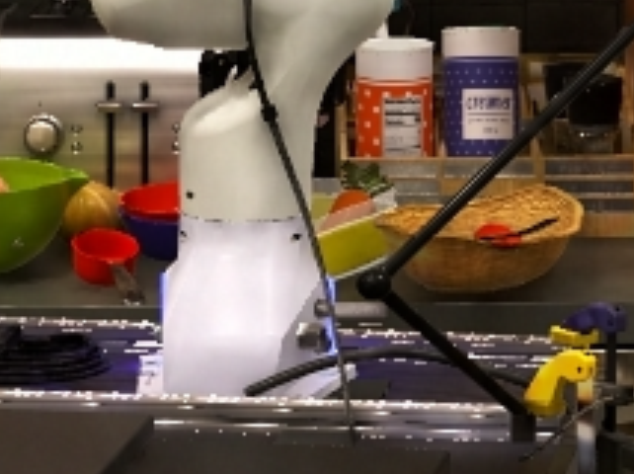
Is it the green mixing bowl at (28, 214) or pixel (546, 114) that's farther from the camera?
1: pixel (546, 114)
2: the green mixing bowl at (28, 214)
2
Quick one: depth of pixel (608, 37)?
1: 9.05 m
2: 13.24 m
3: 6.18 m
4: 4.23 m
4
Where along the depth axis is pixel (404, 466), counting from the camera?
1: 2.87 m
2: 0.70 m
3: 1.41 m
1
How far does pixel (555, 34) lie from the point of view of this shot?
1: 4.23 m
2: 8.24 m
3: 16.07 m
1
